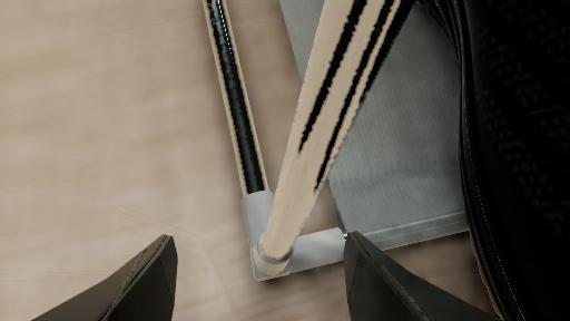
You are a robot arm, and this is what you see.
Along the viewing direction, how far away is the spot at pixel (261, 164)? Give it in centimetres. Roughly 21.0 centimetres.
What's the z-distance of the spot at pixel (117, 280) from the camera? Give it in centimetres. Estimated at 10.8 centimetres.
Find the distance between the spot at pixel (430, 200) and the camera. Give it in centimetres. Close to 20.8 centimetres.
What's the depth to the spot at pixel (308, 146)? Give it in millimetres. About 94 millimetres from the camera.
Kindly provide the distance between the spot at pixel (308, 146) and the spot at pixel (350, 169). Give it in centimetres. Around 12.2 centimetres, point to point.
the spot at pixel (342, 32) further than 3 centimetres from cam Yep
